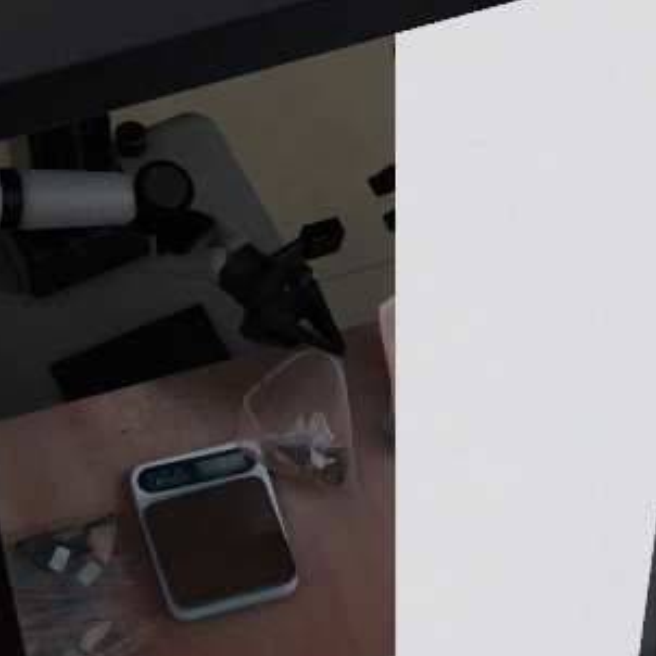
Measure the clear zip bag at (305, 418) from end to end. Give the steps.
Physical span ≈ 13.2 cm
Endpoints: (294, 477), (319, 350)
Apparent span = √((319 - 294)² + (477 - 350)²) = 129 px
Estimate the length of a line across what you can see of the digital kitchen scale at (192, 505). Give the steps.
Physical span ≈ 13.3 cm
Endpoints: (149, 549), (277, 510)
Apparent span = √((277 - 149)² + (549 - 510)²) = 134 px
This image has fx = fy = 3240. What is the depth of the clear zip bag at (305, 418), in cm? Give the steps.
Depth = focal length × physical span / apparent span = 3240 × 13.2 / 129 = 331.5 cm
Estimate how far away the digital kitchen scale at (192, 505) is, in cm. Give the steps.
Depth = focal length × physical span / apparent span = 3240 × 13.3 / 134 = 321.6 cm
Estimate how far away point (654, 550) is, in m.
2.359
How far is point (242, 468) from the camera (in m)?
3.263
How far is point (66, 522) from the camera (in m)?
3.259
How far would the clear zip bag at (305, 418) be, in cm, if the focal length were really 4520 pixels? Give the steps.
Depth = focal length × physical span / apparent span = 4520 × 13.2 / 129 = 462.5 cm
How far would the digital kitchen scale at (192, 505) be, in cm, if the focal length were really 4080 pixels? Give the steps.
Depth = focal length × physical span / apparent span = 4080 × 13.3 / 134 = 405.0 cm
